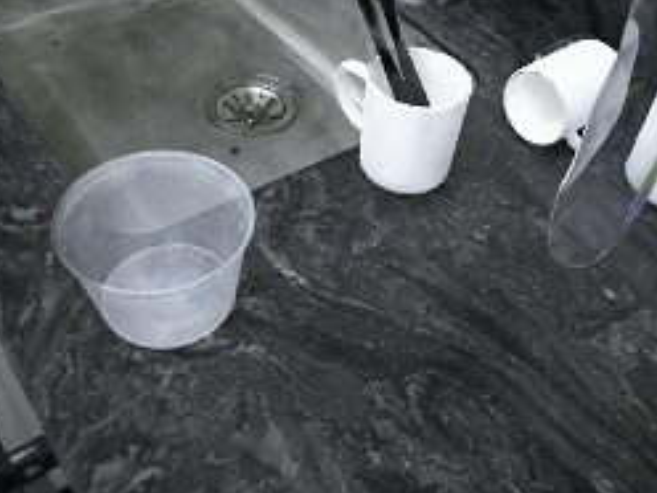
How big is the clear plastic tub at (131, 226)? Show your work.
True span ≈ 12.6 cm
Edge pixels: (107, 161), (225, 320)
Apparent span = sqrt((225 - 107)^2 + (320 - 161)^2) = 198 px
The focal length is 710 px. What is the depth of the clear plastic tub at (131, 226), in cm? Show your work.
Depth = focal length * true span / apparent span = 710 * 12.6 / 198 = 45.2 cm
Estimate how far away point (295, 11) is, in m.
0.917
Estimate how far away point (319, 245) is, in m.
0.524
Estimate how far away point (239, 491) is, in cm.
39.6
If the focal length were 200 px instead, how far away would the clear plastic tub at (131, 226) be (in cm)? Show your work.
Depth = focal length * true span / apparent span = 200 * 12.6 / 198 = 12.7 cm
